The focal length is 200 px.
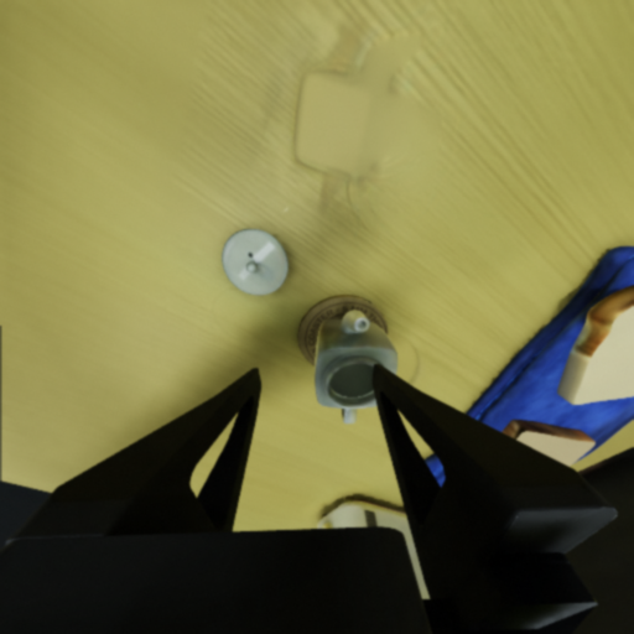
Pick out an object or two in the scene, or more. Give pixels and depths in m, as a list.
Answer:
- gray teapot lid [266, 266]: 0.165 m

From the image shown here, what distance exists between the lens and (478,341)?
21.9 centimetres

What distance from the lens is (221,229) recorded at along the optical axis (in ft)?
0.551

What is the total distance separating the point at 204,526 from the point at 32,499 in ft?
3.604

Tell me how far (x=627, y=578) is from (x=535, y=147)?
1.742ft

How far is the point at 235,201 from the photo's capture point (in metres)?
0.159

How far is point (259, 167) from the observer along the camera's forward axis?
0.150 metres

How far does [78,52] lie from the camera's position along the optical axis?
12.3cm

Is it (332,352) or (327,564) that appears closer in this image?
(327,564)

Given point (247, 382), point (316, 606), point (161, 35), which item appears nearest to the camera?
point (316, 606)

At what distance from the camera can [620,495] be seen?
297mm

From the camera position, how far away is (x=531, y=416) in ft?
0.773

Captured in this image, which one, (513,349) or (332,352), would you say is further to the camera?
(513,349)

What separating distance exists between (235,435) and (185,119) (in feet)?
0.662

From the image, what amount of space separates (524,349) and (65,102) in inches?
17.23

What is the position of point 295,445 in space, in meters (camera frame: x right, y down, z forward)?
(-0.032, 0.189, 0.297)

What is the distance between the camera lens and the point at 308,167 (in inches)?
5.90

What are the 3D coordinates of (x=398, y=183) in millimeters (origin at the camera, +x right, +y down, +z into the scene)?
(62, -102, 155)
